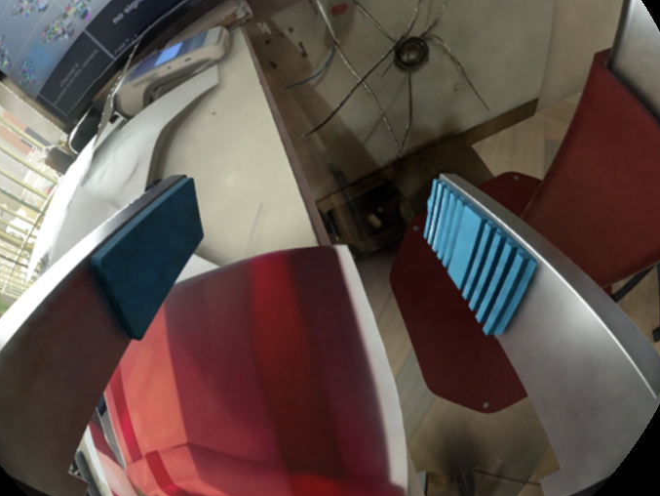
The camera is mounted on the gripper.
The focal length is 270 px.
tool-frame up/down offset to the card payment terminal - Up by 8.3 centimetres
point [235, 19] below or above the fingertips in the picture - Above
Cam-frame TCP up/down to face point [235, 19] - Up
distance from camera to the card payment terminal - 27.2 centimetres
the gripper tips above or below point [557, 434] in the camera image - Above
